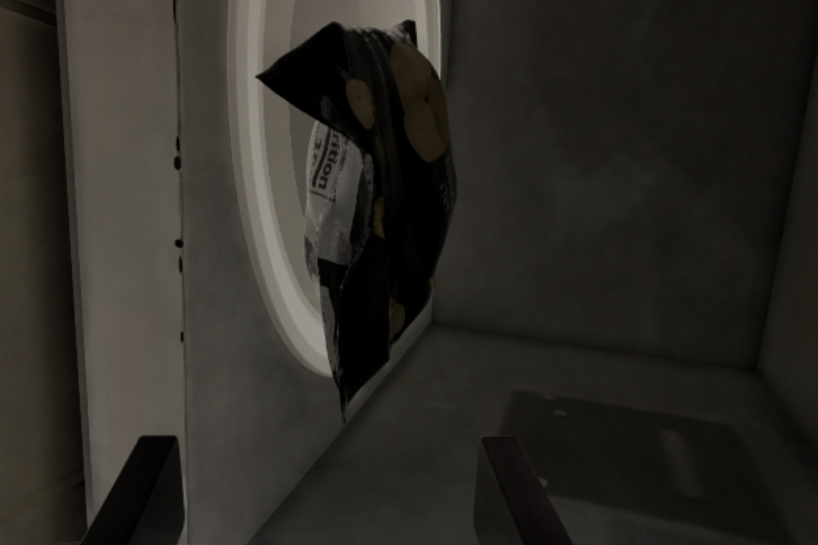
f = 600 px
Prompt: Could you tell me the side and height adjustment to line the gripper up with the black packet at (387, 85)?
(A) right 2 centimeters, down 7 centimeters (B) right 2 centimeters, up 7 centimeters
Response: (B)

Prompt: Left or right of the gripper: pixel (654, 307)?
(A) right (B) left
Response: (A)

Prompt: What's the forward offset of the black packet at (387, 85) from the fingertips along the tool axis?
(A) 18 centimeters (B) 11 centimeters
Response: (B)

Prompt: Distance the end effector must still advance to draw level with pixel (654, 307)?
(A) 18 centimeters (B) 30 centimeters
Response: (B)

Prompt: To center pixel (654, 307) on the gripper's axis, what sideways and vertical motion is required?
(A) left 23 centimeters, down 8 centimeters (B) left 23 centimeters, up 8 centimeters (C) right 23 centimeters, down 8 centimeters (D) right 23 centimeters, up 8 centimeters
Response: (C)

